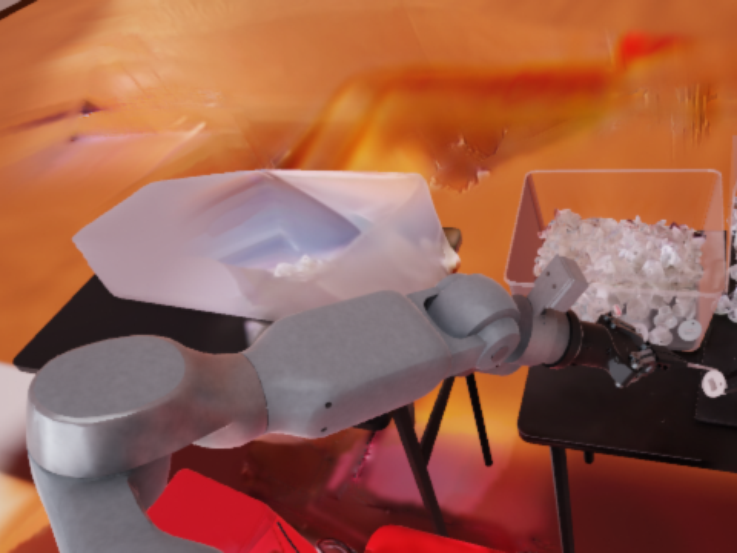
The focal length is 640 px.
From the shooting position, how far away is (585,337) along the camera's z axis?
0.675m

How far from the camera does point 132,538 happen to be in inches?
15.36

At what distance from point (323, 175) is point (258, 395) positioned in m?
0.911

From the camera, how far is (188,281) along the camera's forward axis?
1.290 meters

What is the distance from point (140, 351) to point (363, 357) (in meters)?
0.174

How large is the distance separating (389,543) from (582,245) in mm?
607

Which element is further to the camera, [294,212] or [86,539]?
[294,212]

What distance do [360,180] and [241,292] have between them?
0.319m

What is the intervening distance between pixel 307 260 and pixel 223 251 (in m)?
0.207

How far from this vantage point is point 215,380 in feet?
1.565

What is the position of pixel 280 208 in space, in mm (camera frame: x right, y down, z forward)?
(-181, -141, 1324)

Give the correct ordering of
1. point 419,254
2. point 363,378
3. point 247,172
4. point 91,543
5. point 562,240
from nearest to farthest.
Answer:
point 91,543 < point 363,378 < point 562,240 < point 419,254 < point 247,172

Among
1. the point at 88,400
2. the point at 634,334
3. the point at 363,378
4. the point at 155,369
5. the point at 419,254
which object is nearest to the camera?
the point at 88,400

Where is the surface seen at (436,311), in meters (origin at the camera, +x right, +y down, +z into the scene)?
(0.069, 0.035, 0.635)

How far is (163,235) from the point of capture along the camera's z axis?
1394 millimetres

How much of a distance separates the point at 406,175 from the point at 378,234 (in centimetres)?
15.4

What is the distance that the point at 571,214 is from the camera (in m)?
1.090

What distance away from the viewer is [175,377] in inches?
17.69

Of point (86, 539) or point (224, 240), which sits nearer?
point (86, 539)

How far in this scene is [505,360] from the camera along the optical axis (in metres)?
0.675

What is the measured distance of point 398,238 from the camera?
116.5cm

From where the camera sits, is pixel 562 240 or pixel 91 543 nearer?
pixel 91 543

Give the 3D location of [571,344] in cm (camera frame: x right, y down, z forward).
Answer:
(21.5, 7.2, 65.8)
